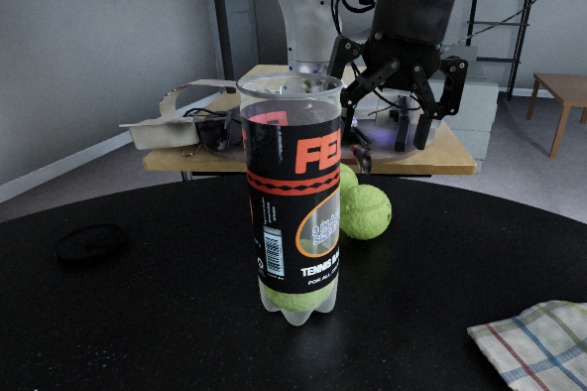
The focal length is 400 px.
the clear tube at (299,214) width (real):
7.2 cm.
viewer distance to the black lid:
46.5 cm.
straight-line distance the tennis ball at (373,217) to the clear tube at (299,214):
17.2 cm.
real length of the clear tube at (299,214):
21.5 cm.
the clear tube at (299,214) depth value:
30.2 cm.
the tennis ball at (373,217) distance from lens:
46.1 cm.
